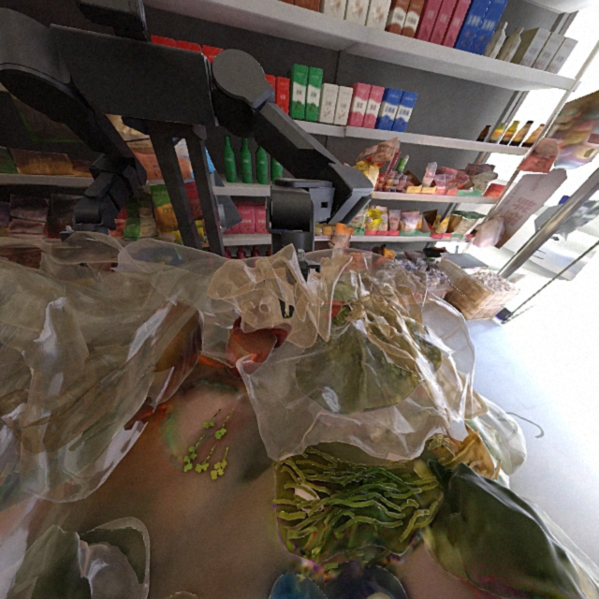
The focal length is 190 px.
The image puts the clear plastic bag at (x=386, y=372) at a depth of 30.7 cm.
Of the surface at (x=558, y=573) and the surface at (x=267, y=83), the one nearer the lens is the surface at (x=558, y=573).
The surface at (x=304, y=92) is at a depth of 110.9 cm.
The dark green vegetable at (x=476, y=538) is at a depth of 25.7 cm.
